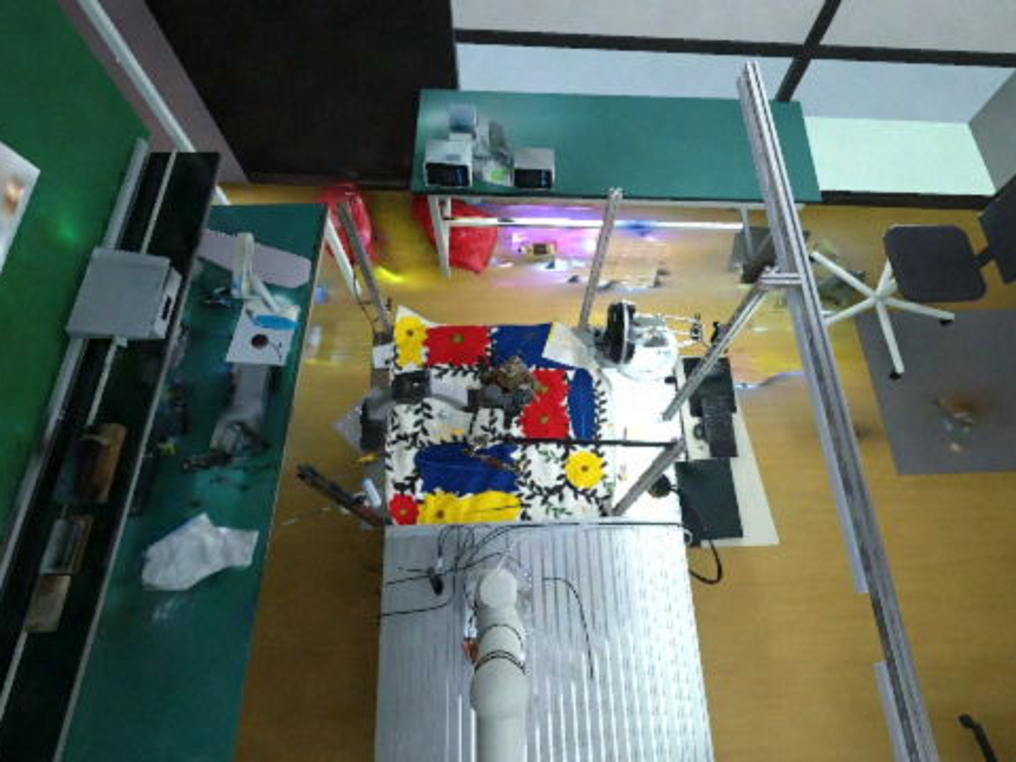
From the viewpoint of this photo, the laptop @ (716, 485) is 2.24 m away.
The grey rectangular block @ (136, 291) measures 0.26 m across.
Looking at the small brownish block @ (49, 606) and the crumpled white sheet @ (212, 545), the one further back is the crumpled white sheet.
